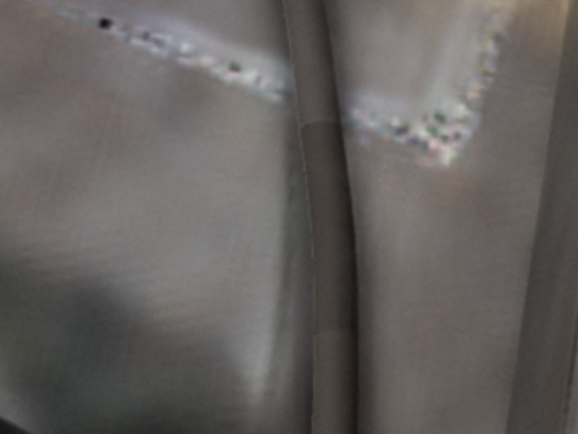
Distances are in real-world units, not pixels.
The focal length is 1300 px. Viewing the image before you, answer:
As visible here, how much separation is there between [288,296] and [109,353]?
3.2 centimetres

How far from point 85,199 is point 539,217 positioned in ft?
0.27

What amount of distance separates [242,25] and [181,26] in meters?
0.01

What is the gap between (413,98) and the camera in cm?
24.4

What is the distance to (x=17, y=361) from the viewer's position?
0.23 metres

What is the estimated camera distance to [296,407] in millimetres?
224

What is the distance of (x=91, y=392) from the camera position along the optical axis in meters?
0.23

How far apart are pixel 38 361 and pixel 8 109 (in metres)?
0.05

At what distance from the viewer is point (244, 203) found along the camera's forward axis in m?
0.24

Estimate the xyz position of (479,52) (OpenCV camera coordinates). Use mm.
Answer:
(36, -31, 247)

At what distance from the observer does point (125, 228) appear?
0.24m

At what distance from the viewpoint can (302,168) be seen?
0.786 feet

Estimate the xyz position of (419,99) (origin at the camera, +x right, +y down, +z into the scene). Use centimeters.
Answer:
(2.5, -2.2, 24.4)

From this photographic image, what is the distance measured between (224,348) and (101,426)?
2.5 cm

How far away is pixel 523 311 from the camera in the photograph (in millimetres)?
228

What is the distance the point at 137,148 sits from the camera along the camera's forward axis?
0.793 feet

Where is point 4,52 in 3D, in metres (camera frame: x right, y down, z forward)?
(-0.053, -0.031, 0.249)

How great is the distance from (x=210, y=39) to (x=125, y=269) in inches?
1.87
